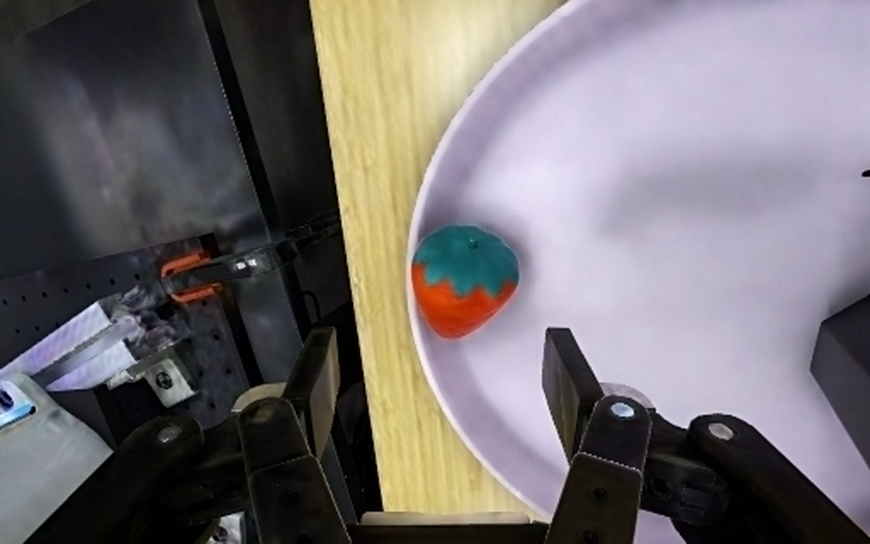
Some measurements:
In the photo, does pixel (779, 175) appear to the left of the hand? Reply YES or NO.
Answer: NO.
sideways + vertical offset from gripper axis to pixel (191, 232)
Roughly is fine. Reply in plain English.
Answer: It's 16 centimetres left and 2 centimetres down in the gripper's frame.
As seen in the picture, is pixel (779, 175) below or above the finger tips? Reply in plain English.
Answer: In the picture, pixel (779, 175) is above the finger tips.
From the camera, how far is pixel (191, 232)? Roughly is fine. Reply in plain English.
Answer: The depth is 32 centimetres.
